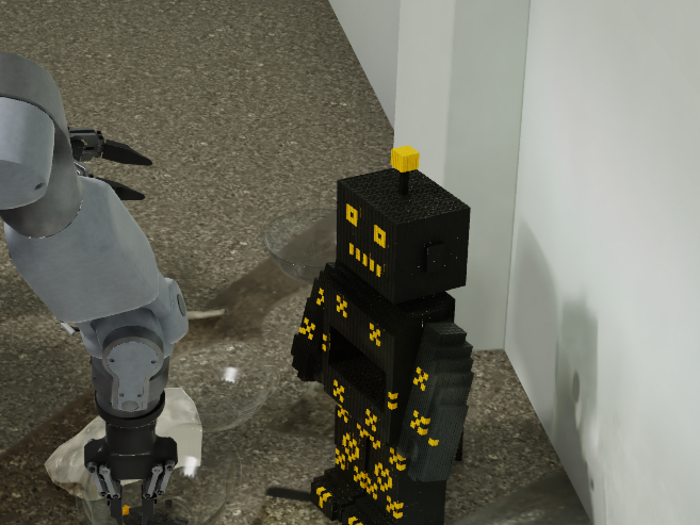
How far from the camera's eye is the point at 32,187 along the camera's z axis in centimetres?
189.7

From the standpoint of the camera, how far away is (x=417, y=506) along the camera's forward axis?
2.567 m

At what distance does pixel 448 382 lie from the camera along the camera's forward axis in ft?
7.968

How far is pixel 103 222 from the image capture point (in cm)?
203.1

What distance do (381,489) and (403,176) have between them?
0.362 meters

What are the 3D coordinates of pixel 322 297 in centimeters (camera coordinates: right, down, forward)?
(-3.0, 3.9, 258.6)

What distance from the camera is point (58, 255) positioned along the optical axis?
203.2 cm

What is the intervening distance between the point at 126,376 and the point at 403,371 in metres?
0.369

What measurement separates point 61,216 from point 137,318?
0.228m

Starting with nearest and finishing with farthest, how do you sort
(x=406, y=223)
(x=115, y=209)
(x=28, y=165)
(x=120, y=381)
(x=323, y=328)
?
(x=28, y=165) → (x=115, y=209) → (x=120, y=381) → (x=406, y=223) → (x=323, y=328)

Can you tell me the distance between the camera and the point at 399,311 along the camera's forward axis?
8.068 feet

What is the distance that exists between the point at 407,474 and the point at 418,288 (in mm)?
223

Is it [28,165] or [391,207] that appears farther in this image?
[391,207]

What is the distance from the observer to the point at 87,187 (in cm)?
203.2

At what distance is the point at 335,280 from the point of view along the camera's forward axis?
253.9 centimetres

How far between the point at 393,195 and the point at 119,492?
41.7 cm

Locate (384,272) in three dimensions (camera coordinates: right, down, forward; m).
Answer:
(0.035, 0.010, 2.439)

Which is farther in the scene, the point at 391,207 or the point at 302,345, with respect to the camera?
the point at 302,345

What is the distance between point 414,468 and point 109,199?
1.858 ft

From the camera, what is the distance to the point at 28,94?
1.900 m

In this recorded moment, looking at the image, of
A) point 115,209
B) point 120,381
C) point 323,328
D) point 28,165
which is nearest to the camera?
point 28,165

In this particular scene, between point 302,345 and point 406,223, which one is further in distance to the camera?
point 302,345

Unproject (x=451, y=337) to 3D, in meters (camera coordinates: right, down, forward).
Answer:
(0.105, 0.077, 2.432)
